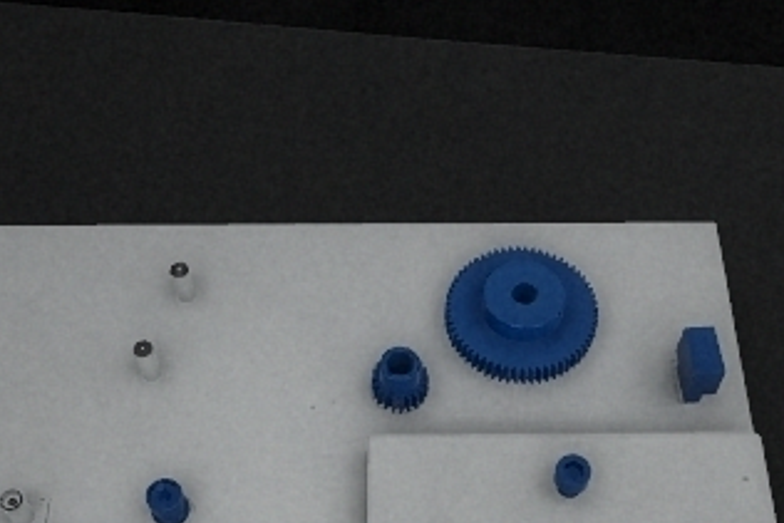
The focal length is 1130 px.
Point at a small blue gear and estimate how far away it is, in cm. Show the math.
Pixel: (408, 375)
Edge pixels: (400, 347), (400, 413)
Size in the image = 413 - 347 = 66 px
Real size ≈ 2.7 cm
Depth = focal length × real size / size in the image = 1130 × 2.7 / 66 = 46.2 cm
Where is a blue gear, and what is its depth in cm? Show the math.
Pixel: (509, 296)
Edge pixels: (444, 314), (597, 314)
Size in the image = 597 - 444 = 153 px
Real size ≈ 6.3 cm
Depth = focal length × real size / size in the image = 1130 × 6.3 / 153 = 46.5 cm
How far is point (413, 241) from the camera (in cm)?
49.3
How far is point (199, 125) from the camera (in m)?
0.537
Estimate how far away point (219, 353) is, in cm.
46.4
